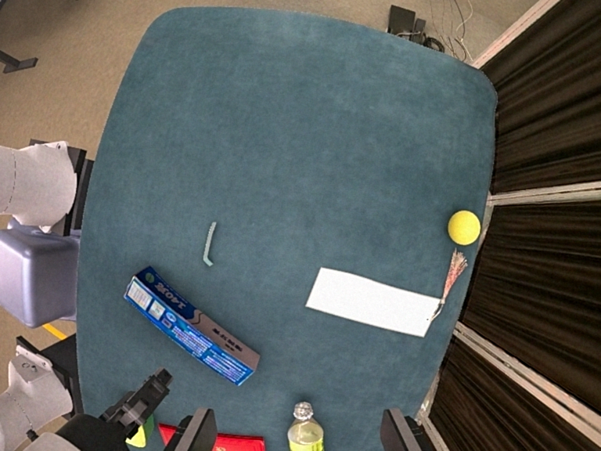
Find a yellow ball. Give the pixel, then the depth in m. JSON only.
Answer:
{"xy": [458, 225], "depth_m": 0.367}

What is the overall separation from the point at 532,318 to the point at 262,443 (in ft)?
2.62

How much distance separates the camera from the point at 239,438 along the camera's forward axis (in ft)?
1.34

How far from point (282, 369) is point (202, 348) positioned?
0.452 feet

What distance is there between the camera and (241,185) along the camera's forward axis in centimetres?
40.9

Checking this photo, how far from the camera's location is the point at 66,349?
50.1 centimetres

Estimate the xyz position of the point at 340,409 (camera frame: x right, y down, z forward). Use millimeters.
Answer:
(70, 326, 415)

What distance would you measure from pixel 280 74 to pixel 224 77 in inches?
3.67

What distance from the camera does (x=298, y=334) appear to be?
413 millimetres

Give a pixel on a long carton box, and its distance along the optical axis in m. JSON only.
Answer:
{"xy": [228, 353], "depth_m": 0.363}

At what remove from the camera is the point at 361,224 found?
409 millimetres

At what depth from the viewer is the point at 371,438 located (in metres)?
0.42

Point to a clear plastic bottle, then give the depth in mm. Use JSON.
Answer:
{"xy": [307, 428], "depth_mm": 366}

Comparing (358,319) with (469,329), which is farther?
(469,329)

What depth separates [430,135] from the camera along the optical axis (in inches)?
16.00

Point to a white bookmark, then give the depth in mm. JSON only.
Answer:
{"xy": [365, 300], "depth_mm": 409}

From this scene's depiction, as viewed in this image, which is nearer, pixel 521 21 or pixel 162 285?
pixel 162 285

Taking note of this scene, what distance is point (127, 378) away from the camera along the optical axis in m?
0.42

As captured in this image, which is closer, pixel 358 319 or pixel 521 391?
pixel 358 319

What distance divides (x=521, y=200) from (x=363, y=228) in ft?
3.04

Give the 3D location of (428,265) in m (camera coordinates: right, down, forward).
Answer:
(0.205, 0.063, 0.410)
